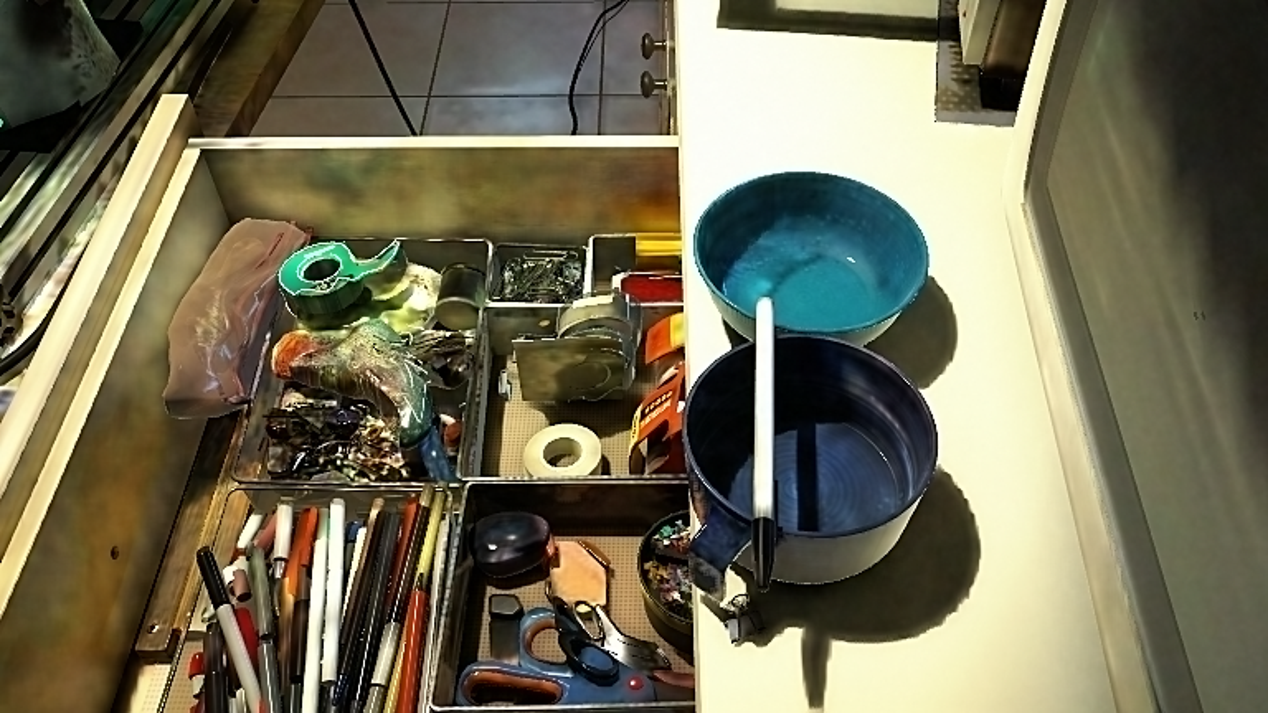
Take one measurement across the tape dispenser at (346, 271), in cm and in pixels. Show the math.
Actual span: about 9.0 cm
Opposite edges: (282, 293), (404, 253)
Span in the image = sqrt((404 - 282)^2 + (293 - 253)^2) = 128 px
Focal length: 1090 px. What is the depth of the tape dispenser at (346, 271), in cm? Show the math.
Distance = focal length * actual span / span in the image = 1090 * 9.0 / 128 = 76.6 cm
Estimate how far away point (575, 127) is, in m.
2.18
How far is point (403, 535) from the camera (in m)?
0.68
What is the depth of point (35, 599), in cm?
57.0
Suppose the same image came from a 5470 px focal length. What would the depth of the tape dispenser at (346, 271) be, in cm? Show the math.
Distance = focal length * actual span / span in the image = 5470 * 9.0 / 128 = 384.6 cm
